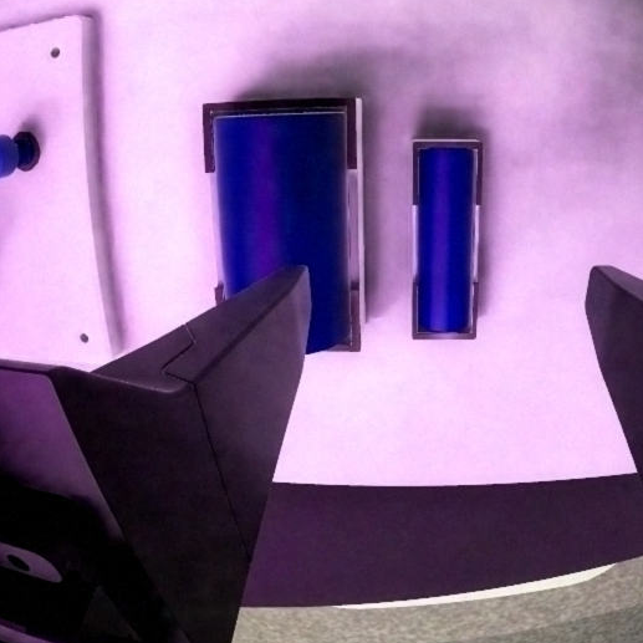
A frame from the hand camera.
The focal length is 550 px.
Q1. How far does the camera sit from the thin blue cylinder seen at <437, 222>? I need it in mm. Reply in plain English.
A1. The range from the camera to the thin blue cylinder seen at <437, 222> is 137 millimetres.

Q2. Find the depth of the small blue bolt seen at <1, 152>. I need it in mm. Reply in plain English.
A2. In this image, the depth of the small blue bolt seen at <1, 152> is roughly 135 millimetres.

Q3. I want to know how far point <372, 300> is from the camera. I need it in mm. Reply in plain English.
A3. The image puts point <372, 300> at a depth of 163 millimetres.

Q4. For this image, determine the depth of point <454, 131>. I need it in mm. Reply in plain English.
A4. Point <454, 131> sits 141 millimetres from the camera.

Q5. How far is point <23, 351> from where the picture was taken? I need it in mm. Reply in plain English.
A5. Measured from the camera, point <23, 351> is 181 millimetres away.

